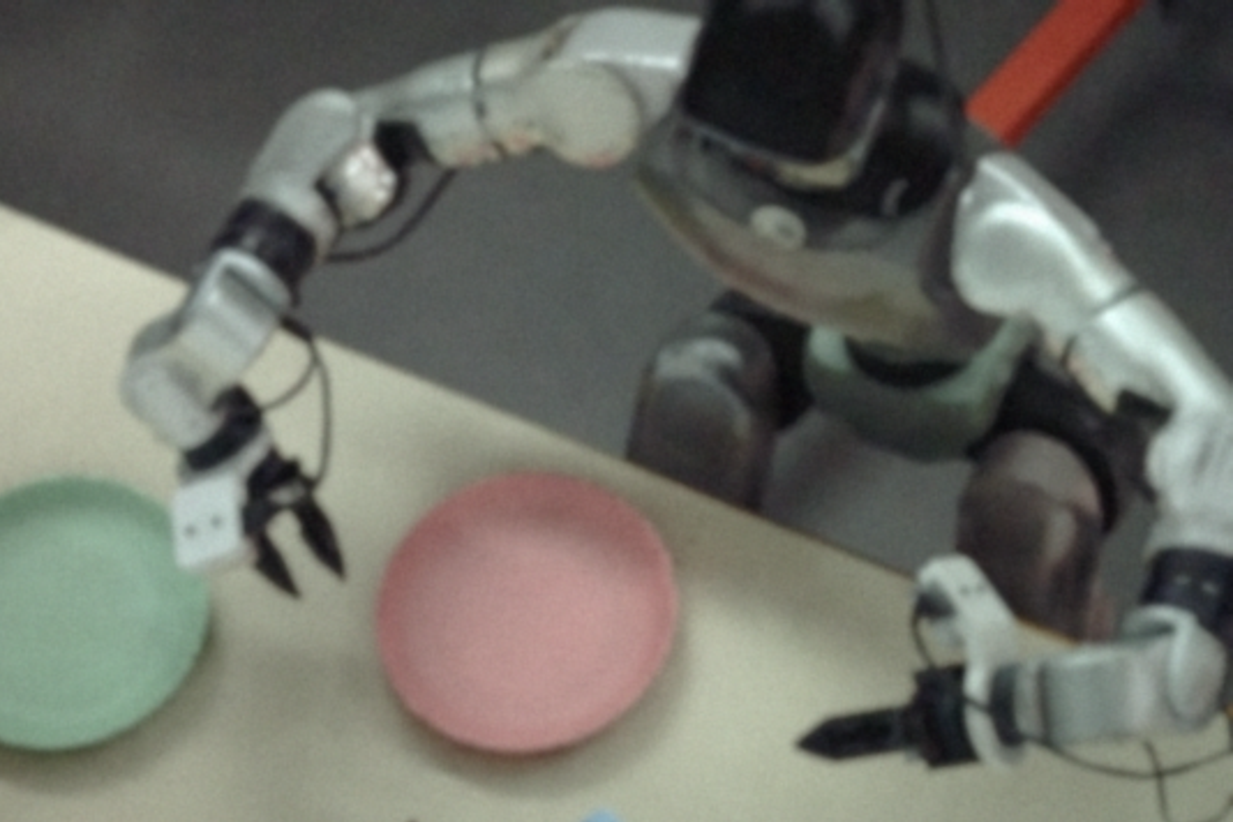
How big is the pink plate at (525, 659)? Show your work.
Actual size ~ 19.4 cm
Opposite edges: (374, 610), (676, 610)
Apparent size = 676 - 374 = 302 px
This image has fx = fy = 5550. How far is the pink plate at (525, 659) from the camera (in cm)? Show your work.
Distance from the camera = focal length * actual size / apparent size = 5550 * 19.4 / 302 = 356.5 cm
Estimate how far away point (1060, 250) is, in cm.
326.6
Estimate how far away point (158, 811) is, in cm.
354.0
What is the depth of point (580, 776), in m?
3.510
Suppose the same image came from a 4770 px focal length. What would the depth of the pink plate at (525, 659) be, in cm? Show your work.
Distance from the camera = focal length * actual size / apparent size = 4770 * 19.4 / 302 = 306.4 cm
